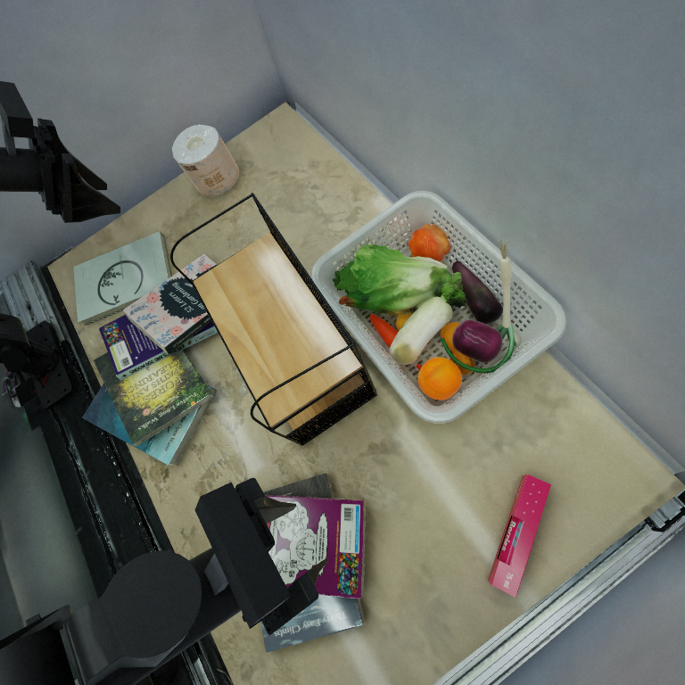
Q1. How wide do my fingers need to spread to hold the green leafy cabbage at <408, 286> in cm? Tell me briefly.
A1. 11.4 cm wide.

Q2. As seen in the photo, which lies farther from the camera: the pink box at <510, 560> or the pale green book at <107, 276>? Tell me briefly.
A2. Probably the pale green book.

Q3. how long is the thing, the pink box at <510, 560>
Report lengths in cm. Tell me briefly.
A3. Looks like 16.0 cm.

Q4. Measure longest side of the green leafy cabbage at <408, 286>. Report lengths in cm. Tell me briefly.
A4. Maybe 17.7 cm.

